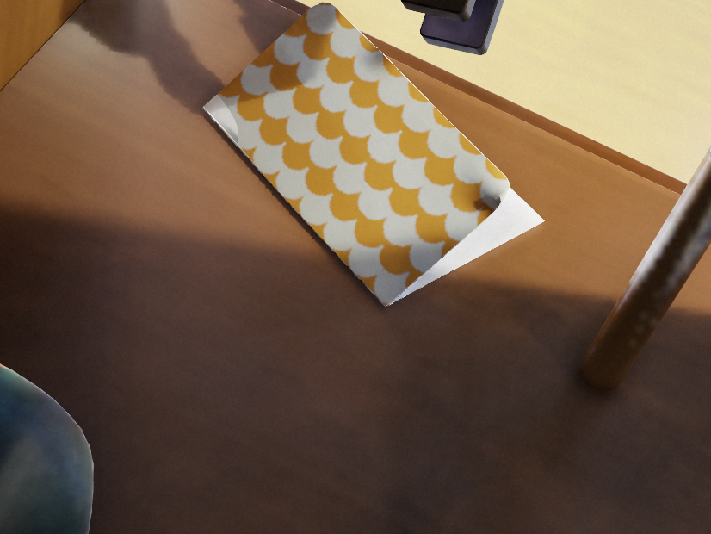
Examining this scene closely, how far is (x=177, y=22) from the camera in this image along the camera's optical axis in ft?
1.625

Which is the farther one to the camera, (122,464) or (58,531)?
(122,464)

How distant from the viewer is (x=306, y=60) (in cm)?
46.4

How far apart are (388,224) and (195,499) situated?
4.25 inches

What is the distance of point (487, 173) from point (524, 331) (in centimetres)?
4.9

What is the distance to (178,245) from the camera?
43.5 centimetres

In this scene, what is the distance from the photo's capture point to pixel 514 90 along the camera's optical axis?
220.9 centimetres

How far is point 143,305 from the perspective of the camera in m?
0.419

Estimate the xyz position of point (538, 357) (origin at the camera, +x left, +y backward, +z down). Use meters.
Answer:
(-0.054, -0.441, 0.027)

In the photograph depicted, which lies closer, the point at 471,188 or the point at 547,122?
the point at 471,188

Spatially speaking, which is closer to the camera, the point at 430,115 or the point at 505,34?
the point at 430,115

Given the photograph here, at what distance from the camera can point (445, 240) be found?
0.439m

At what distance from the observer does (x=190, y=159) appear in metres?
0.458

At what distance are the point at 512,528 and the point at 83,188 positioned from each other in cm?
16.0

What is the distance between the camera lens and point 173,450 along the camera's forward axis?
39.1 centimetres

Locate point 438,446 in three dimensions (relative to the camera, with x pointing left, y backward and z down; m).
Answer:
(-0.023, -0.412, 0.050)

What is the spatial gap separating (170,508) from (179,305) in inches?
2.59

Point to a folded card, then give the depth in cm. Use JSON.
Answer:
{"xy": [352, 172], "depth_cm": 45.1}
